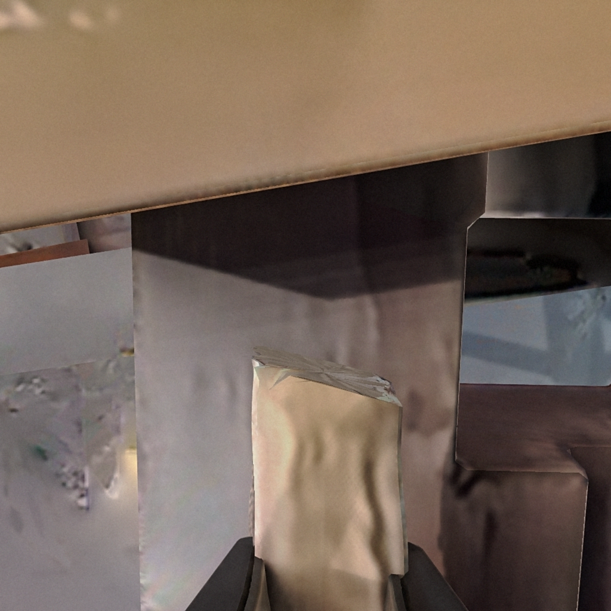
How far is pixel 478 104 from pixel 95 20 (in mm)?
38

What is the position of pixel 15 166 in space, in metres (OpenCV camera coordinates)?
(-0.029, -0.014, 0.071)

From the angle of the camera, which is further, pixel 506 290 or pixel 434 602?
pixel 506 290

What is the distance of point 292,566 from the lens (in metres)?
0.09

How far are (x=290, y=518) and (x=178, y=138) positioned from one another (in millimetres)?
47

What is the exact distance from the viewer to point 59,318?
198 millimetres

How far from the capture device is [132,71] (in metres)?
0.07

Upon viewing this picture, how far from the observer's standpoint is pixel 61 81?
6.9 centimetres

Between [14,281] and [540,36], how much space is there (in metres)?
0.17

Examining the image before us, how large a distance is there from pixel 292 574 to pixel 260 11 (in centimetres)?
6.4

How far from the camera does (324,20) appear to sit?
6.8 cm

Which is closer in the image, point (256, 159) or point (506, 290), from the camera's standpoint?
point (256, 159)

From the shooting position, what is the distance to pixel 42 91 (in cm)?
6.9

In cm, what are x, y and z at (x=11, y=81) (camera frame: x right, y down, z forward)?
(-2.9, -2.2, 6.9)

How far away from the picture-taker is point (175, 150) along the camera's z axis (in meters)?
0.07

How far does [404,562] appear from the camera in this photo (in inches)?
3.30
